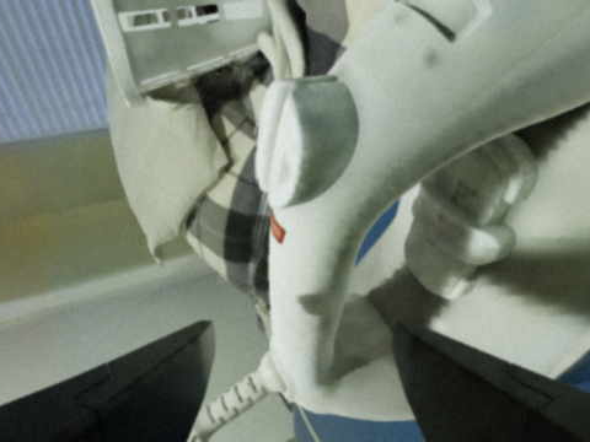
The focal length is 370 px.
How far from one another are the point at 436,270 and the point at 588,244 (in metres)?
0.052

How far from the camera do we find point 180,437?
80 millimetres

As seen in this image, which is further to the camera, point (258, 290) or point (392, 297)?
point (258, 290)

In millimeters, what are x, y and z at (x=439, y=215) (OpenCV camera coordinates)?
(53, -2, 135)

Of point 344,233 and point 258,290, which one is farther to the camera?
point 258,290

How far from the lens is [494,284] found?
140mm

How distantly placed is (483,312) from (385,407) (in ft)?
0.205

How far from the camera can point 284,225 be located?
103mm

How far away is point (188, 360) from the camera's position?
0.083 meters

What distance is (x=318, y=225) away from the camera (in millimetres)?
95

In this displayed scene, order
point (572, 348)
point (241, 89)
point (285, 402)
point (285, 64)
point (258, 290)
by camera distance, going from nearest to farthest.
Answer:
point (572, 348) → point (285, 64) → point (241, 89) → point (258, 290) → point (285, 402)

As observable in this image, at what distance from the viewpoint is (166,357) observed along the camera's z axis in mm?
73

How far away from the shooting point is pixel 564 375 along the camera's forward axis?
0.482ft

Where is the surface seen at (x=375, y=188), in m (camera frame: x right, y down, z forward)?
(0.019, -0.008, 0.089)

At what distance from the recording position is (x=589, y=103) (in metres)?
0.099

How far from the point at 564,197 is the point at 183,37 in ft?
1.679
